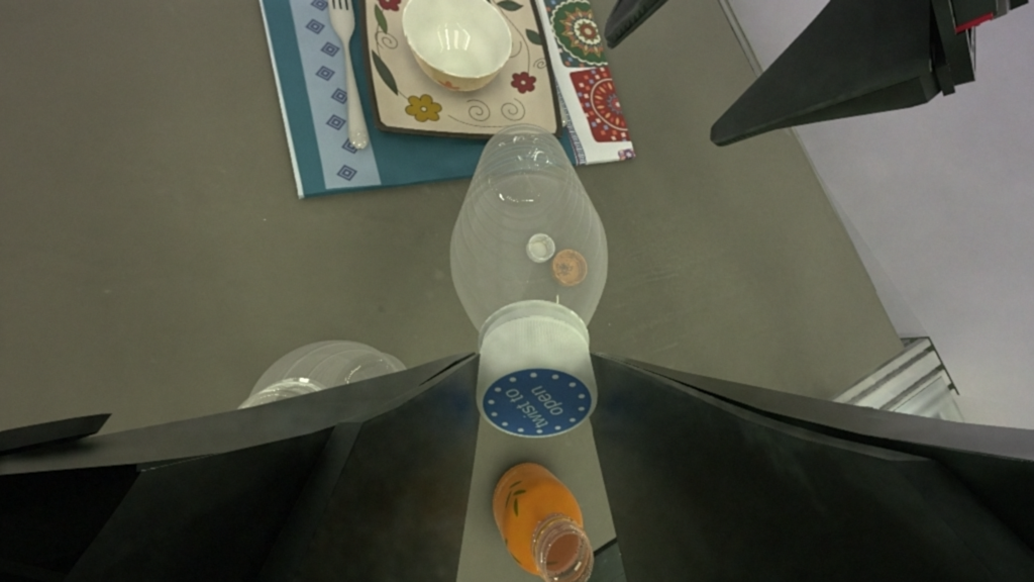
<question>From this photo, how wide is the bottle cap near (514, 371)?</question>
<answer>2.8 centimeters</answer>
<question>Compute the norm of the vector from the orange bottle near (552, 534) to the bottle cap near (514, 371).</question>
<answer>20.5 centimeters</answer>
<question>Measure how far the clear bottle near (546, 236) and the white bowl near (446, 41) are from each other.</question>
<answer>39.2 centimeters</answer>
